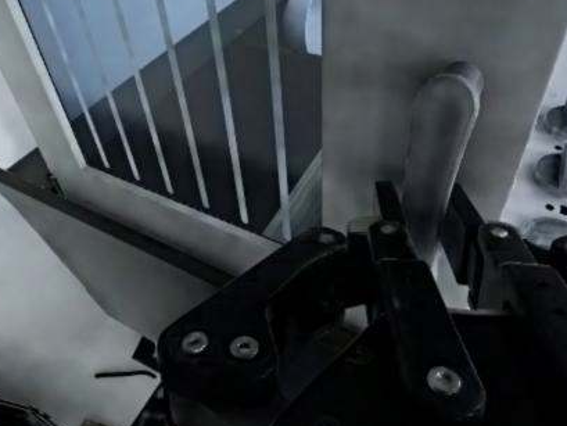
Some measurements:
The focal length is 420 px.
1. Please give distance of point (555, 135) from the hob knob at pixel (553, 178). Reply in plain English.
That's roughly 2.4 inches.
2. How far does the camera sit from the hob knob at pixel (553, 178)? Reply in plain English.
Roughly 12.1 inches from the viewpoint.
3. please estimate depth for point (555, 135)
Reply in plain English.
Roughly 13.4 inches from the viewpoint.
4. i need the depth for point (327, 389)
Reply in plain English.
Approximately 3.1 inches.
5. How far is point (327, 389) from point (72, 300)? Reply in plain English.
My estimate is 21.7 inches.
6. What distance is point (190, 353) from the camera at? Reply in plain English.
Somewhere near 3.4 inches.
